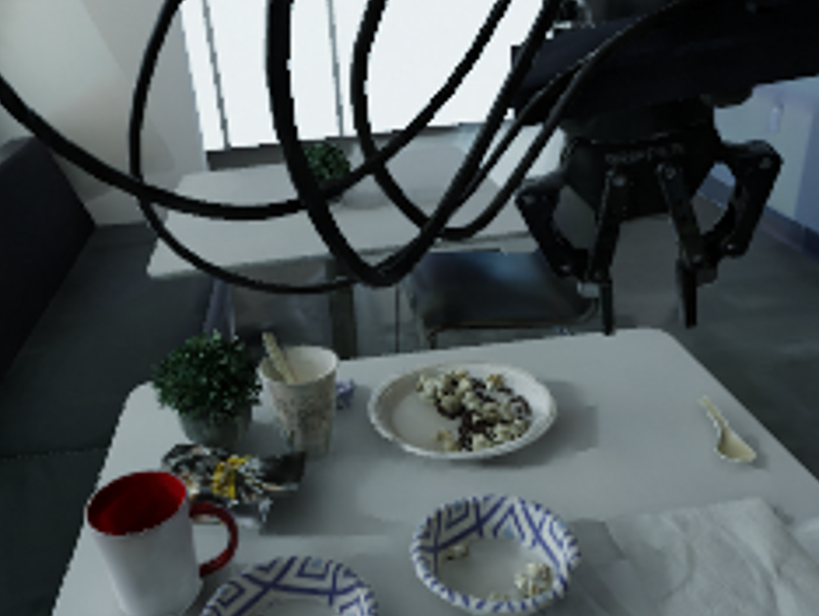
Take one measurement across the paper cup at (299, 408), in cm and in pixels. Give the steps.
Actual size ~ 12.2 cm
Opposite edges: (299, 347), (299, 451)
Apparent size = 451 - 347 = 104 px
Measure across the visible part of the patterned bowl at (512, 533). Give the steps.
Actual size ~ 14.5 cm
Opposite edges: (413, 556), (580, 556)
Apparent size = 580 - 413 = 167 px
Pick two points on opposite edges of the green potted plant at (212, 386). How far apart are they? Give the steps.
Actual size ~ 12.3 cm
Opposite edges: (178, 421), (251, 348)
Apparent size = sqrt((251 - 178)**2 + (421 - 348)**2) = 103 px
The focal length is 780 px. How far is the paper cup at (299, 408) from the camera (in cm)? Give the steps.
Distance = focal length * actual size / apparent size = 780 * 12.2 / 104 = 91.5 cm
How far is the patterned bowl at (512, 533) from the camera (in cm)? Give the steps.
Distance = focal length * actual size / apparent size = 780 * 14.5 / 167 = 67.7 cm
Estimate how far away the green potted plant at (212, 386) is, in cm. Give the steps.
Distance = focal length * actual size / apparent size = 780 * 12.3 / 103 = 93.1 cm
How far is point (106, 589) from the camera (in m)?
0.746
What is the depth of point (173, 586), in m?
0.690
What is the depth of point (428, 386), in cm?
100.3
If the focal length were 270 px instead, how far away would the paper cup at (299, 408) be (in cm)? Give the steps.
Distance = focal length * actual size / apparent size = 270 * 12.2 / 104 = 31.7 cm
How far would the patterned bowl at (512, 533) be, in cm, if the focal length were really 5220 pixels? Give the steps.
Distance = focal length * actual size / apparent size = 5220 * 14.5 / 167 = 453.2 cm
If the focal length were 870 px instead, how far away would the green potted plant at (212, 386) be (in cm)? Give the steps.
Distance = focal length * actual size / apparent size = 870 * 12.3 / 103 = 103.9 cm
